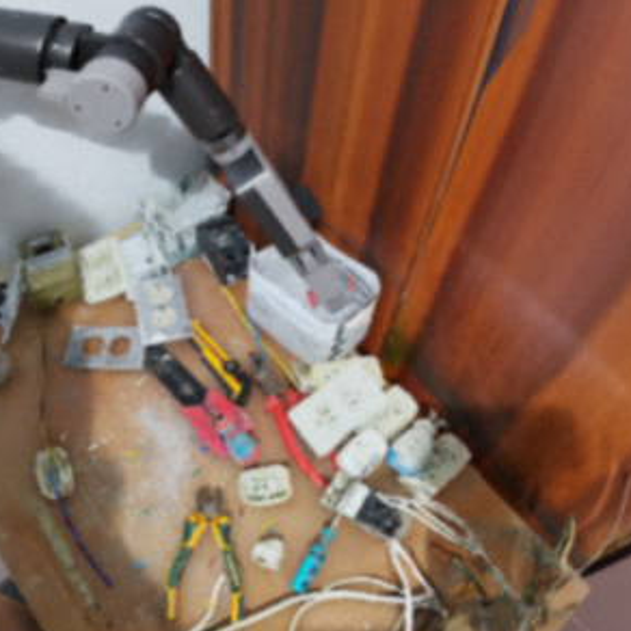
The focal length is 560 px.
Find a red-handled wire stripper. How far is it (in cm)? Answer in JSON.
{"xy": [173, 379], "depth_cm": 71.6}
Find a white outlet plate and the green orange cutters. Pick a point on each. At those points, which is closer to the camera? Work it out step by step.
White outlet plate: at (342, 392), depth ≈ 69.1 cm
Green orange cutters: at (182, 558), depth ≈ 58.1 cm
Depths: 58.1 < 69.1
Answer: green orange cutters
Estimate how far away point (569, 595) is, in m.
0.60
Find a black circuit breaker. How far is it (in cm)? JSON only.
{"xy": [234, 249], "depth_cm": 77.6}
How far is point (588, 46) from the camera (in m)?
0.36
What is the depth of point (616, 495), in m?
0.54
